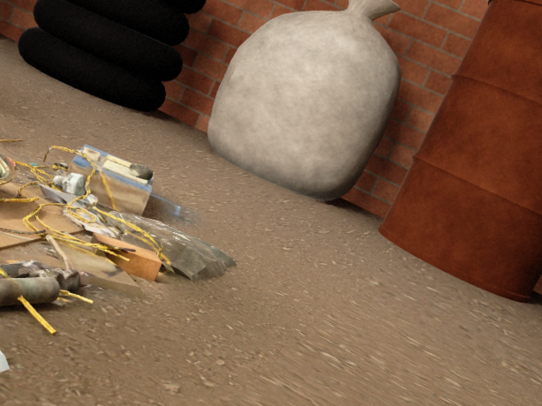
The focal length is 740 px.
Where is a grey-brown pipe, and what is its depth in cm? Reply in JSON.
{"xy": [39, 289], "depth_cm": 79.2}
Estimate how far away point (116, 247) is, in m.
1.009
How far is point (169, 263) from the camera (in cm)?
113.1
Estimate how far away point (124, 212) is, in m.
1.338
